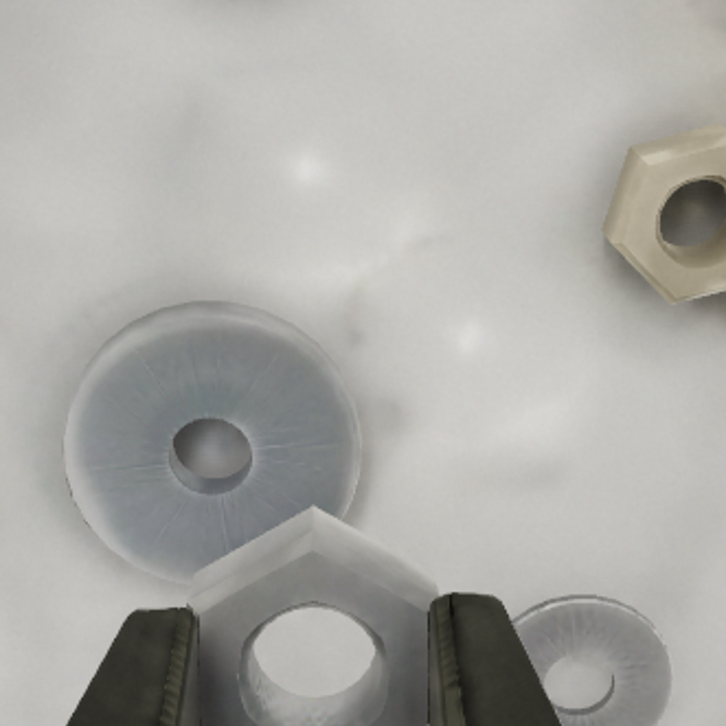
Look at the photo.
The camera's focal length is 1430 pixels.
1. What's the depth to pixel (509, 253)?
17 cm
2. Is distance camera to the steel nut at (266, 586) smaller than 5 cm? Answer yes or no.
no
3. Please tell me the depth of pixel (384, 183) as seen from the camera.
16 cm
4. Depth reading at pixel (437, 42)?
16 cm
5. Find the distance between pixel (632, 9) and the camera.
16 cm
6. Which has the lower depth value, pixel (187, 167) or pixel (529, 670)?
pixel (529, 670)
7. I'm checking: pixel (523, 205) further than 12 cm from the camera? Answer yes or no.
yes
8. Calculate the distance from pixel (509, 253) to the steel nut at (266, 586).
8 cm
